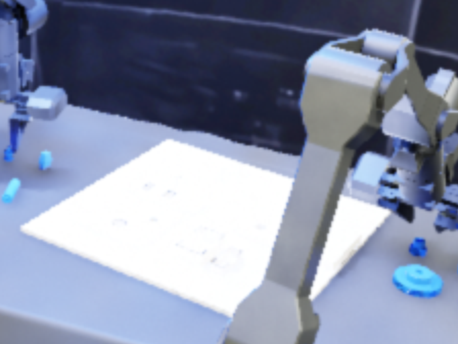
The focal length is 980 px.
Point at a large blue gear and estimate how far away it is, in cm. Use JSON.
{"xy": [420, 283], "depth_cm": 124.7}
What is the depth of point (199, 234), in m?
1.305
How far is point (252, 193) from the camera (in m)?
1.457
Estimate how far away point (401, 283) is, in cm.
124.8
